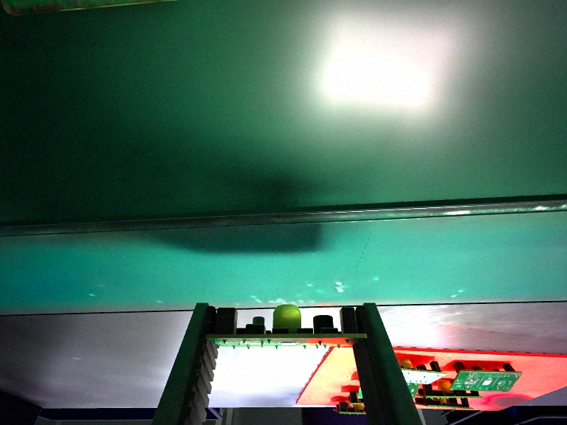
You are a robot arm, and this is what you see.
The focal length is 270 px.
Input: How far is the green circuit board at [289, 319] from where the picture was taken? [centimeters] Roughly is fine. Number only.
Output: 11
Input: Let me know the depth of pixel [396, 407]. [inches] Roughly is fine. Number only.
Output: 3
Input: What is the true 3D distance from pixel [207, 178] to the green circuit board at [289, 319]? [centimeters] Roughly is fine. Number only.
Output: 7
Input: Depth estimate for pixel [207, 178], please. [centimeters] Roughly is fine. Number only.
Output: 12
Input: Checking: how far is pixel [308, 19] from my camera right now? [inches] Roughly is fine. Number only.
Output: 3
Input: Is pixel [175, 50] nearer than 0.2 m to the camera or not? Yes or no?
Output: Yes.
